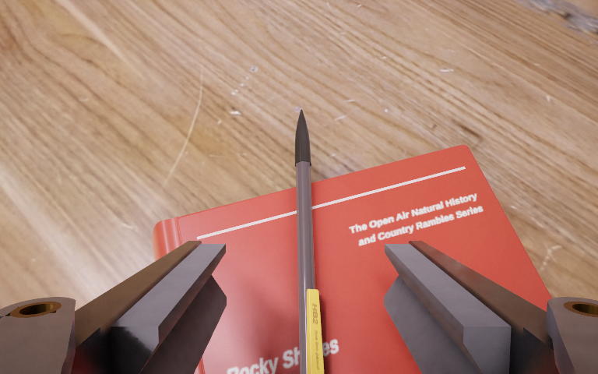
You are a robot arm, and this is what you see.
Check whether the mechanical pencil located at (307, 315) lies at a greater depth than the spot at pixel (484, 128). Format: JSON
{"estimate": false}
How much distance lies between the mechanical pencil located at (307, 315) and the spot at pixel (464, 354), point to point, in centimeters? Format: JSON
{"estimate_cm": 9.3}
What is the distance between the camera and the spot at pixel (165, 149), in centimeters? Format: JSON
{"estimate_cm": 25.5}
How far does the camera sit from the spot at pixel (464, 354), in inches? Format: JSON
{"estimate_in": 3.0}
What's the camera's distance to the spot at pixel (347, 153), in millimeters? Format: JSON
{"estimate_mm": 253}
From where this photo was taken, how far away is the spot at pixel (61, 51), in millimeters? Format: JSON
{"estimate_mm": 290}
